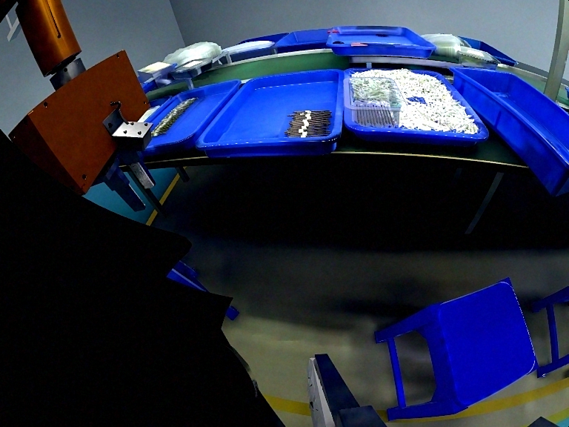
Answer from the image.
**Question:** Is the gap between the fingertips and point <112, 181> smaller than 30 centimeters?
[A] Yes [B] No
**Answer:** A

**Question:** Vertical offset of point <298, 146> w.r.t. gripper axis, gripper frame.
[A] down: 23 centimeters [B] up: 23 centimeters
**Answer:** B

**Question:** Distance of point <30, 142> from the gripper fingertips?
[A] 3 centimeters [B] 11 centimeters [C] 6 centimeters [D] 21 centimeters
**Answer:** D

**Question:** Please say if point <298, 146> is on the left or right of the tool.
[A] right [B] left
**Answer:** A

**Question:** What is the remaining forward travel for the fingers to reach point <298, 146>?
[A] 33 centimeters [B] 66 centimeters
**Answer:** A

